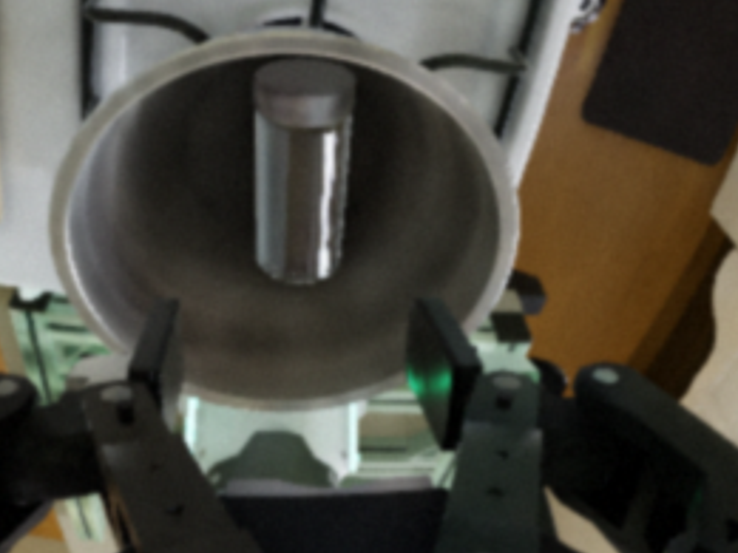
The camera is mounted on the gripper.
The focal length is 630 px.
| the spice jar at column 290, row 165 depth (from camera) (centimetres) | 25.7 |
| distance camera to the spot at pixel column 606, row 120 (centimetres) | 141.6 |
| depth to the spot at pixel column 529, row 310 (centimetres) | 69.2 |
